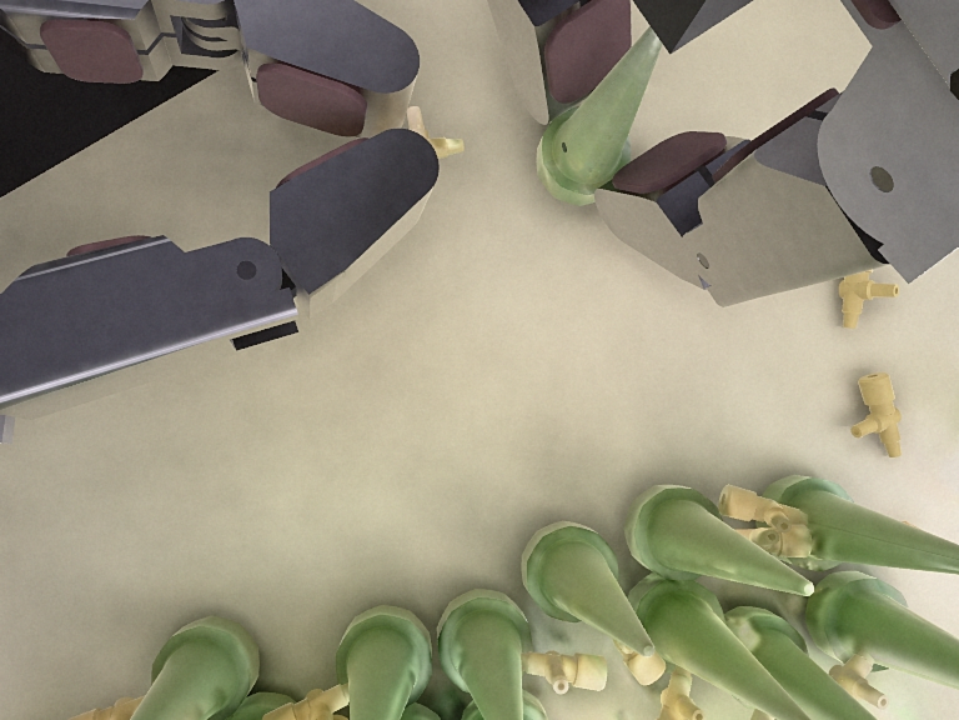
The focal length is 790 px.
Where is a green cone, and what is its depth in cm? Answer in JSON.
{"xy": [661, 513], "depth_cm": 25.1}
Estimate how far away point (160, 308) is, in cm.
19.6
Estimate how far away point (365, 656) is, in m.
0.23
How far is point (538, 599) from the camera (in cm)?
25.0
